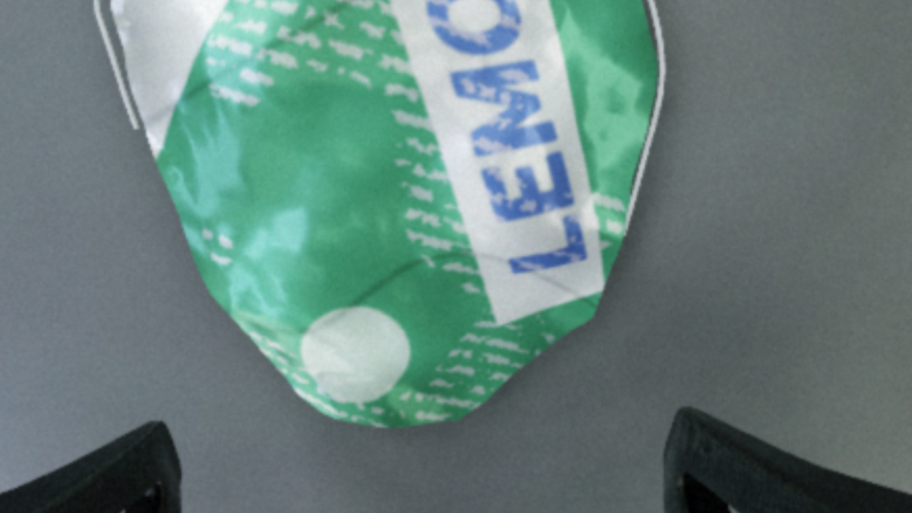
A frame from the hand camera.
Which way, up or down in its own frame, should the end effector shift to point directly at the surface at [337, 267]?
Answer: It's up.
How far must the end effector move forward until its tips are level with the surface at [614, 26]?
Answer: Around 3.2 cm to go.
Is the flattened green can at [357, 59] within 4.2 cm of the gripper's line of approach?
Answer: no
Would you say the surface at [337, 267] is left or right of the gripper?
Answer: It's left for the surface at [337, 267].
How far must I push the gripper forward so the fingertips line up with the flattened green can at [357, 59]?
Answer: Something like 2.4 cm.
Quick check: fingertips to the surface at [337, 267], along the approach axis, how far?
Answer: Around 2.5 cm to go.
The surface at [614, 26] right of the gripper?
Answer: yes
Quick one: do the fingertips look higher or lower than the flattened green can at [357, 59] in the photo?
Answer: The fingertips are lower in the photo.
